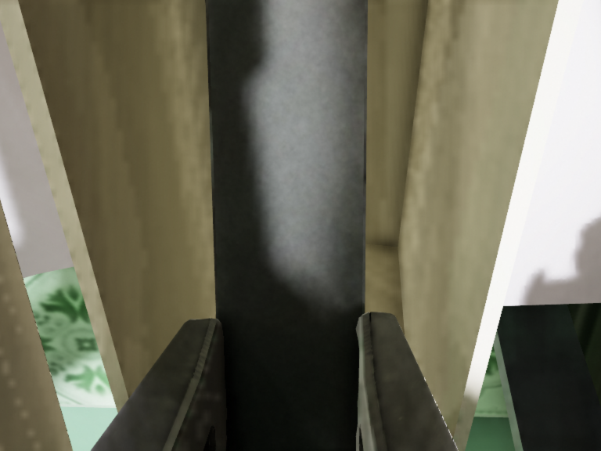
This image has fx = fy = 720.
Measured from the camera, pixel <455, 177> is 0.124 m away.
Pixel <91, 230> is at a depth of 0.096 m.
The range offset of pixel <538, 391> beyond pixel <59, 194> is 0.284 m.
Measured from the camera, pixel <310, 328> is 0.104 m away.
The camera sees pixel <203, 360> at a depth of 0.091 m.
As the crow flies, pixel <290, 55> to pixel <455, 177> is 0.041 m.
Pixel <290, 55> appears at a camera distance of 0.097 m.
